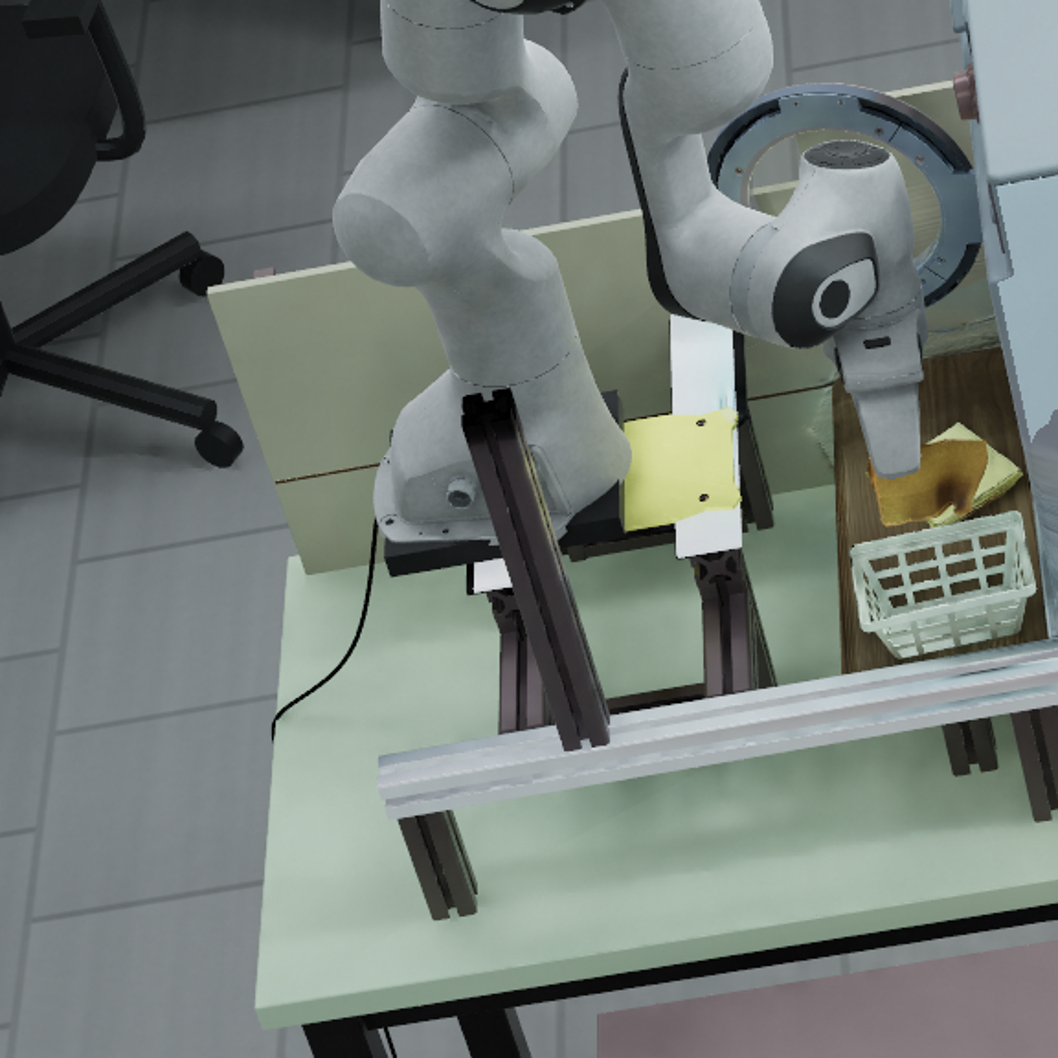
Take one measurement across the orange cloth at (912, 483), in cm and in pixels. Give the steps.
Real size ≈ 9.2 cm
Edge pixels: (874, 489), (984, 472)
Size in pixels = √((984 − 874)² + (489 − 472)²) = 111 px
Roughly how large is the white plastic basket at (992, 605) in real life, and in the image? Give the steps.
Real size ≈ 14.7 cm
Edge pixels: (858, 606), (1032, 569)
Size in pixels = √((1032 − 858)² + (606 − 569)²) = 178 px
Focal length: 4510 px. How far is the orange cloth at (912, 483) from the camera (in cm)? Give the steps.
Distance from the camera = focal length × real size ÷ size in pixels = 4510 × 9.2 ÷ 111 = 373.8 cm
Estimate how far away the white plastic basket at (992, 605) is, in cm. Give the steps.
Distance from the camera = focal length × real size ÷ size in pixels = 4510 × 14.7 ÷ 178 = 372.5 cm
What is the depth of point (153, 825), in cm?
510.2
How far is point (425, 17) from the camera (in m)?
3.442
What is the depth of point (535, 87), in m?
3.576
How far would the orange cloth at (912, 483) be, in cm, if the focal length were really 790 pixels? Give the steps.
Distance from the camera = focal length × real size ÷ size in pixels = 790 × 9.2 ÷ 111 = 65.5 cm
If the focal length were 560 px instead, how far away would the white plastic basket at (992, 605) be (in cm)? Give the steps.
Distance from the camera = focal length × real size ÷ size in pixels = 560 × 14.7 ÷ 178 = 46.2 cm
